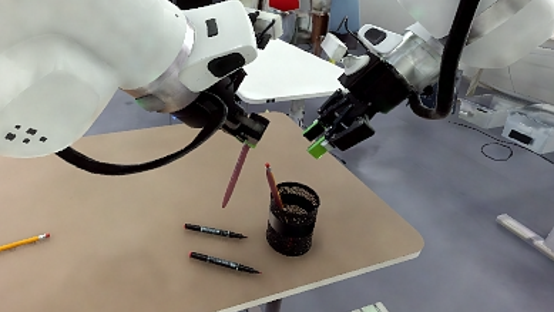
closer to camera (the point at (224, 70) vs the point at (114, 184)) - the point at (224, 70)
larger camera distance the point at (208, 197) or the black mesh pen holder at (292, 230) - the point at (208, 197)
the point at (134, 302) distance from lens - 43.4 centimeters
real distance the point at (224, 70) to the black mesh pen holder at (292, 230) - 33.7 centimeters
the point at (408, 54) vs the point at (408, 298) nearer - the point at (408, 54)
the point at (192, 214) distance from lens - 59.6 centimeters
